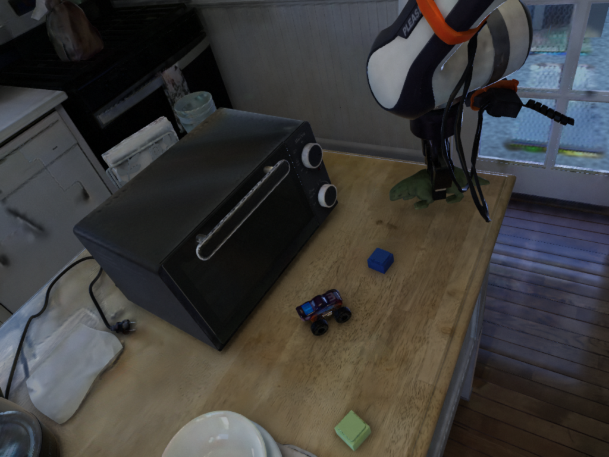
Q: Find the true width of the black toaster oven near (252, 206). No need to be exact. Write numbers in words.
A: forty-one centimetres
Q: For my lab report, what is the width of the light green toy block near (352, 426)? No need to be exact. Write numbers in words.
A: four centimetres
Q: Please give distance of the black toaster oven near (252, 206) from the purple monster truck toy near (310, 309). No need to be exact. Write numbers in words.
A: eighteen centimetres
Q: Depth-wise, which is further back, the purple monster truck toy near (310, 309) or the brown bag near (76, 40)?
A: the brown bag
